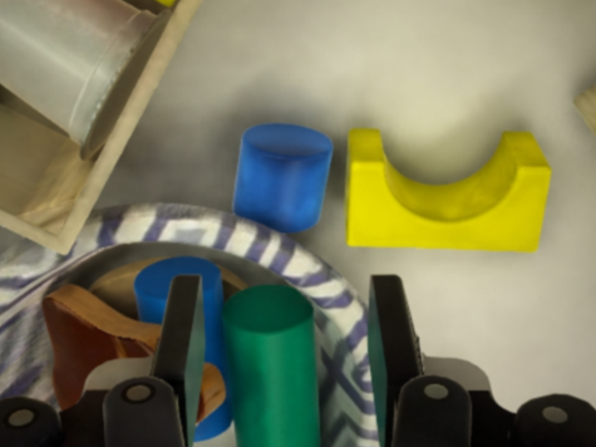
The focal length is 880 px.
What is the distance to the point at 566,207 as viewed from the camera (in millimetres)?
302

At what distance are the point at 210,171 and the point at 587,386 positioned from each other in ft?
0.546

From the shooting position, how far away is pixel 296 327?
285mm

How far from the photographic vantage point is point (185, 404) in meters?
0.157

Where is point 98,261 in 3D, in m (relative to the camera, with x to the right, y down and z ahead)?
(-0.071, 0.014, 0.312)

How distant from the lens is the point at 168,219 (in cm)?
26.3

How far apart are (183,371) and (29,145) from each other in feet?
0.464

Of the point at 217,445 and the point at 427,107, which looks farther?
the point at 217,445

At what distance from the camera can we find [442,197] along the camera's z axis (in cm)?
28.7

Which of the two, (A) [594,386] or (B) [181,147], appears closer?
(B) [181,147]

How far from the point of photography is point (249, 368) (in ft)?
0.950

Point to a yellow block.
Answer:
(500, 221)

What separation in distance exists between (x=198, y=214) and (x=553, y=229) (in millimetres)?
126

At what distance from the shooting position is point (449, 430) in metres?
0.139

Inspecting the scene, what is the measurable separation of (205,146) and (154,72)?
0.252 feet

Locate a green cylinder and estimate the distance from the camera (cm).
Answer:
(272,432), 30.0 cm

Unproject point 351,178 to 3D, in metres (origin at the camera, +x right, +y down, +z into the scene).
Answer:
(0.016, -0.013, 0.265)

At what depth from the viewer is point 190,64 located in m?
0.280

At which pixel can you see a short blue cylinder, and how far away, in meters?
[289, 181], 0.268 meters

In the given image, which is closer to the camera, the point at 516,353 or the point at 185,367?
the point at 185,367
